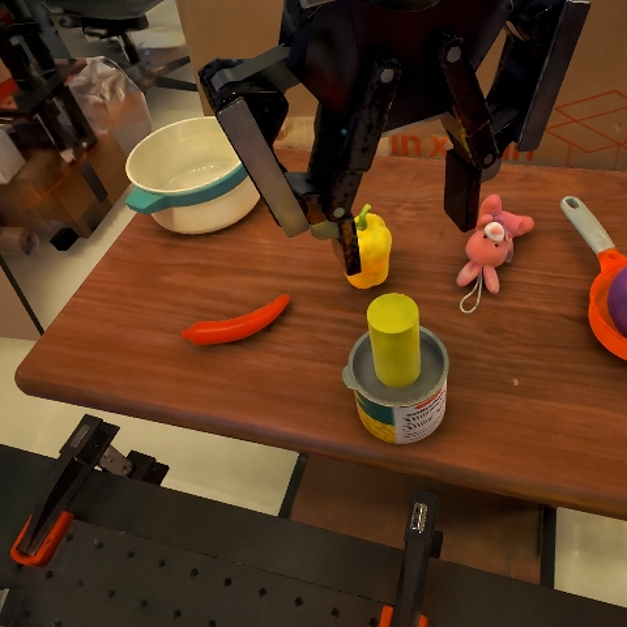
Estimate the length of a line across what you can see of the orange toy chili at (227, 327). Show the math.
Real size ≈ 7.7 cm
Edge pixels: (190, 339), (282, 310)
Apparent size = √((282 − 190)² + (339 − 310)²) = 96 px
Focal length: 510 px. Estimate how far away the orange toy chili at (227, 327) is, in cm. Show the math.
Distance = focal length × real size ÷ apparent size = 510 × 7.7 ÷ 96 = 40.9 cm
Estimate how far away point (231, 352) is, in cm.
42.4
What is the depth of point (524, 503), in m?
0.996
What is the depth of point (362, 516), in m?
1.012
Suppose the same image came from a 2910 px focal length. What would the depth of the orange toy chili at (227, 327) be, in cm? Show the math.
Distance = focal length × real size ÷ apparent size = 2910 × 7.7 ÷ 96 = 233.4 cm
